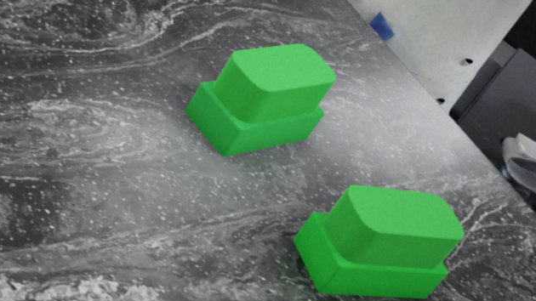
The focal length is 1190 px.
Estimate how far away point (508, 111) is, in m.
1.120
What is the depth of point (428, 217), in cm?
51.7
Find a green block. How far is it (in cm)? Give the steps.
Pixel: (251, 100)
Endpoints: (186, 113), (334, 82)
Apparent size = √((334 − 186)² + (113 − 82)²) = 151 px
True size ≈ 7.2 cm
Distance from the camera = focal length × true size ÷ apparent size = 1190 × 7.2 ÷ 151 = 56.7 cm
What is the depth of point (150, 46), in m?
0.584
